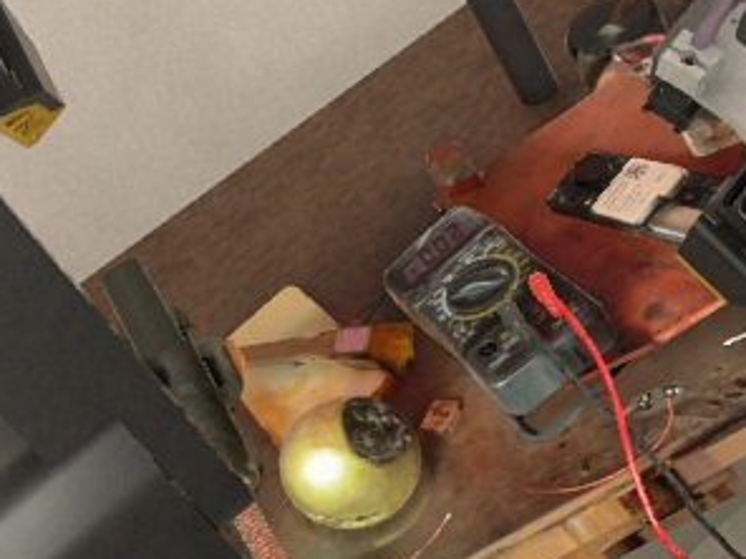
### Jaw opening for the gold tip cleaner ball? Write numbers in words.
Seventy-two millimetres

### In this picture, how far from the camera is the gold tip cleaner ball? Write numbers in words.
Seven hundred sixty-two millimetres

